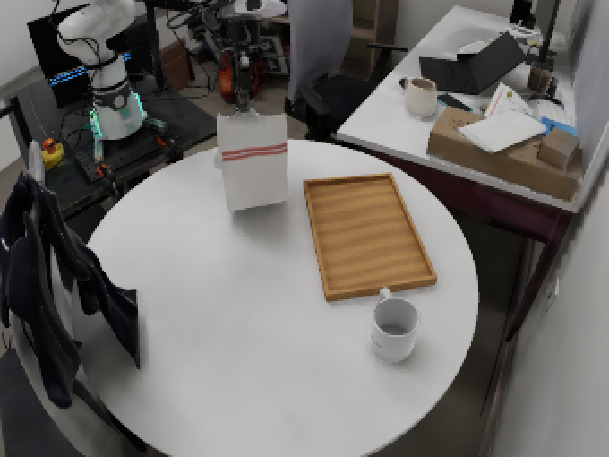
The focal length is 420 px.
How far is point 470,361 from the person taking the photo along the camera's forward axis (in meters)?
1.464

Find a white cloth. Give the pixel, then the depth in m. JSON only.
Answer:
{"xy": [249, 146], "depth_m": 0.807}

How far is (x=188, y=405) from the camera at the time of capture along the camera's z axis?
0.677 m

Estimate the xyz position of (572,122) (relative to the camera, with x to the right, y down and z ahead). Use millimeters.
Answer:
(986, -381, 1293)

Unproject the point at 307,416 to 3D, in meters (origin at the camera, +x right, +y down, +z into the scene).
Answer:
(-0.007, 0.314, 0.660)

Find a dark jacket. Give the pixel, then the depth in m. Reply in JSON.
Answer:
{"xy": [20, 257], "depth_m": 0.458}

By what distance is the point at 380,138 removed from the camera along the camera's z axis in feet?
4.001

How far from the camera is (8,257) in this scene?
0.472 meters

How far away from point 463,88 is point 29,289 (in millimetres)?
1490

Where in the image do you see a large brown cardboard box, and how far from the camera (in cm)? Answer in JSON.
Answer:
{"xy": [540, 176], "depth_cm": 99.4}

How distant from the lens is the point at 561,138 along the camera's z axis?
38.64 inches

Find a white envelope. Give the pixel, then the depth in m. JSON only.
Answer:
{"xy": [497, 131], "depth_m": 1.059}

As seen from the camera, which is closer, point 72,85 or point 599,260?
point 599,260

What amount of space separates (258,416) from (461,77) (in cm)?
142.4

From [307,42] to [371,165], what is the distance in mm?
948

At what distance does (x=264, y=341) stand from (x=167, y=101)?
0.977m

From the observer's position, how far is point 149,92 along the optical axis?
1.440 metres

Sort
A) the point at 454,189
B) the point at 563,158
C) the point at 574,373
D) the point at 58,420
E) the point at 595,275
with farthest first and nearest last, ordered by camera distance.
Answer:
the point at 454,189 → the point at 563,158 → the point at 595,275 → the point at 574,373 → the point at 58,420

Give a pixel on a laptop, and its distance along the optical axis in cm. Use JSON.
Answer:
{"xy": [495, 54], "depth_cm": 145.8}

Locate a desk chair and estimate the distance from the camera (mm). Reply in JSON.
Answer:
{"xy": [328, 18], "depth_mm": 1850}

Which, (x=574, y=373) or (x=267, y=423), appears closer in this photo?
(x=267, y=423)

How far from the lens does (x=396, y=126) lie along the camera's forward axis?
1.268m

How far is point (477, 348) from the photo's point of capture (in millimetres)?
1498
